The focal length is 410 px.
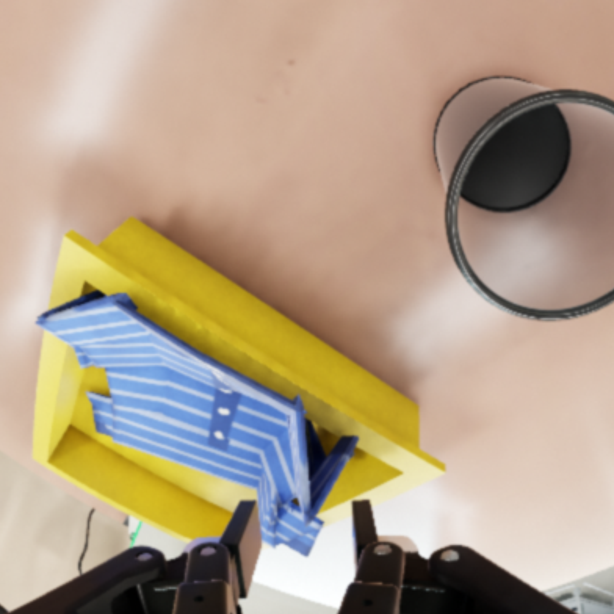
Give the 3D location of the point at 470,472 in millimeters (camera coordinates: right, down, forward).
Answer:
(169, 168, 378)

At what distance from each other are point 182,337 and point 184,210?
8.7cm

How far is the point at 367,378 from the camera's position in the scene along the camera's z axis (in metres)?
0.312

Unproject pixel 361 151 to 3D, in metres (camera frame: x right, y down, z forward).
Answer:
(0.030, -0.089, 0.222)

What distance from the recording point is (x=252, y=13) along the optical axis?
0.184 m

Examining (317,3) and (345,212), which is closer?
(317,3)

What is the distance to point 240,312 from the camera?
0.275 m

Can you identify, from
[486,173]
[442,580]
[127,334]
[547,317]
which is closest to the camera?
[442,580]

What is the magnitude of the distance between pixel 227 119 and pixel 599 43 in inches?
8.47

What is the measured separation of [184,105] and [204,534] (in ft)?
1.604

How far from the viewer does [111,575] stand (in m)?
0.083

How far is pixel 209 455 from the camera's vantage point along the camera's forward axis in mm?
405

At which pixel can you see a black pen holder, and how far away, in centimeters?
(542,158), 19.6 centimeters

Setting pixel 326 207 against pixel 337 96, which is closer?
pixel 337 96

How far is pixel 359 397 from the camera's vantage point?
11.52 inches

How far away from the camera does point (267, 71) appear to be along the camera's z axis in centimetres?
20.3

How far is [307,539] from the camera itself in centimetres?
36.4

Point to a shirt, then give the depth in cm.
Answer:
(202, 406), 36.5 cm

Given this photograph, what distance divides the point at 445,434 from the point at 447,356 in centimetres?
9.7
